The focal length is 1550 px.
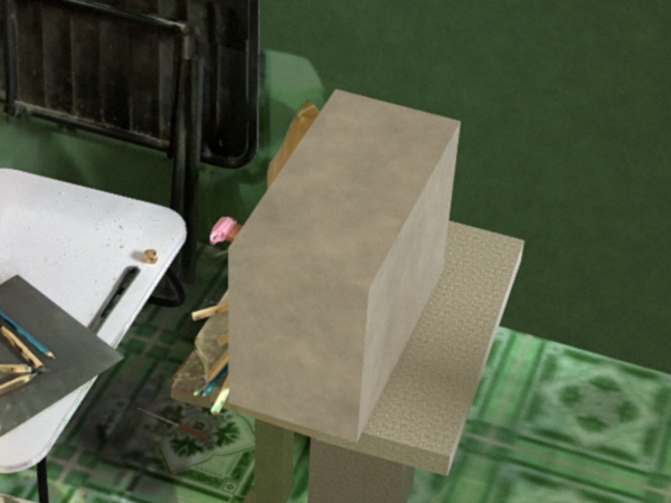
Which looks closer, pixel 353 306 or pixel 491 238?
pixel 353 306

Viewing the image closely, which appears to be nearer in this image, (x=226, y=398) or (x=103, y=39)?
(x=226, y=398)

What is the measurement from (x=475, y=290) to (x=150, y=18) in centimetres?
73.2

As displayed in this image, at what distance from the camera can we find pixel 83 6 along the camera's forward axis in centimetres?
269.2

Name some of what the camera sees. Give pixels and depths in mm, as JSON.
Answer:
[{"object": "large beige box", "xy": [329, 287], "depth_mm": 2050}, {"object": "dark grey sheet", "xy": [86, 353], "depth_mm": 2364}, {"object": "tan chisel", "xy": [21, 381], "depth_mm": 2300}]

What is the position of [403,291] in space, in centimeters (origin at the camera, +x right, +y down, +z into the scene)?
(9.8, 5.8, 224.6)

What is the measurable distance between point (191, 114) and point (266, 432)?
63.1 cm

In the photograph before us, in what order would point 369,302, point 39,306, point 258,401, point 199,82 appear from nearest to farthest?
point 369,302, point 258,401, point 39,306, point 199,82

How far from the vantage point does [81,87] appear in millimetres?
2842

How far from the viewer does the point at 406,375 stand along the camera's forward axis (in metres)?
2.330

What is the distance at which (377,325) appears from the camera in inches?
84.21

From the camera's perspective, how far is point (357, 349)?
2.103 meters

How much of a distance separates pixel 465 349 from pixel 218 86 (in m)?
0.694

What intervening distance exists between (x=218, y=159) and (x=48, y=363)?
0.618m

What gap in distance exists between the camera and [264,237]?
2.093 meters

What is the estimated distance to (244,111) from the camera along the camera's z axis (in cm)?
273.8

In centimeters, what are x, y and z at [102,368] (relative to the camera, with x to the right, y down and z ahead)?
(-35.2, 17.6, 234.2)

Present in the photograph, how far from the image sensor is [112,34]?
9.006 feet
